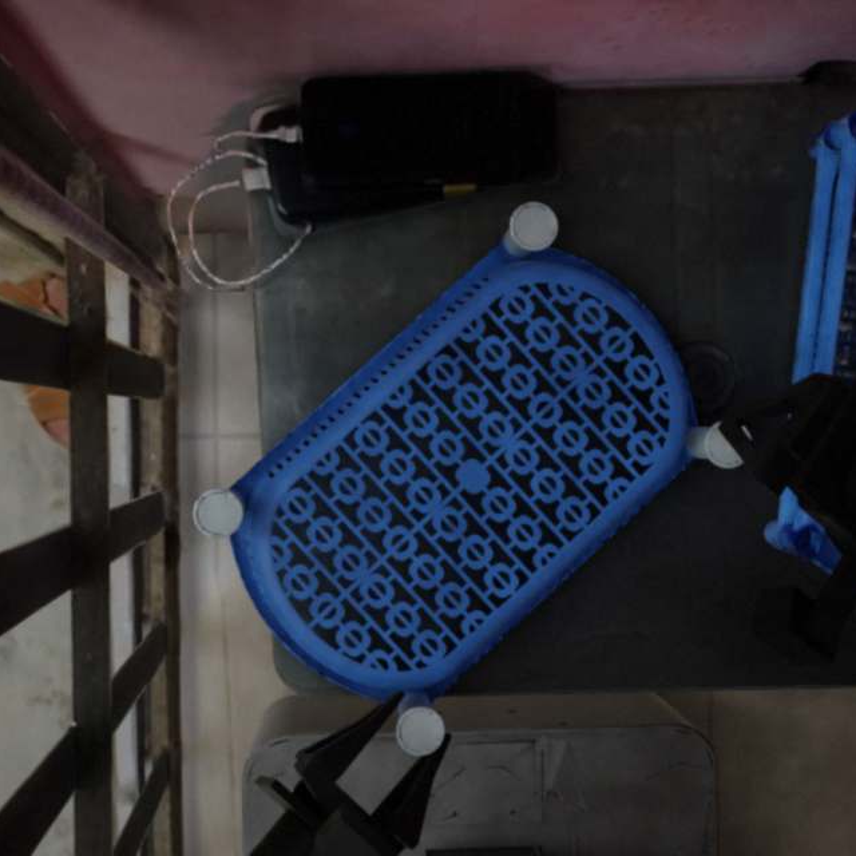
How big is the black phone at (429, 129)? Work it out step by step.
Real size: about 17.5 cm
Edges: (299, 135), (557, 124)
Size in pixels = sqrt((557 - 299)^2 + (135 - 124)^2) = 258 px
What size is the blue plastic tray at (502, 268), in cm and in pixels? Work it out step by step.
Real size: about 32.5 cm
Edges: (280, 641), (645, 306)
Size in pixels = sqrt((645 - 280)^2 + (641 - 306)^2) = 495 px
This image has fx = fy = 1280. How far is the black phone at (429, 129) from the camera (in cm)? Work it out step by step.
Distance = focal length * real size / size in pixels = 1280 * 17.5 / 258 = 86.8 cm
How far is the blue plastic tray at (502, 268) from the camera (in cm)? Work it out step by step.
Distance = focal length * real size / size in pixels = 1280 * 32.5 / 495 = 84.0 cm
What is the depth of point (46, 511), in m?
1.637
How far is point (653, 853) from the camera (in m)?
1.353
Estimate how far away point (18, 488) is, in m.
1.635
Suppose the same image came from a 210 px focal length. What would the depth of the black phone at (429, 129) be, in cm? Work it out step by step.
Distance = focal length * real size / size in pixels = 210 * 17.5 / 258 = 14.2 cm
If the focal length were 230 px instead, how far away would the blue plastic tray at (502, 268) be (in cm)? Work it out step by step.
Distance = focal length * real size / size in pixels = 230 * 32.5 / 495 = 15.1 cm
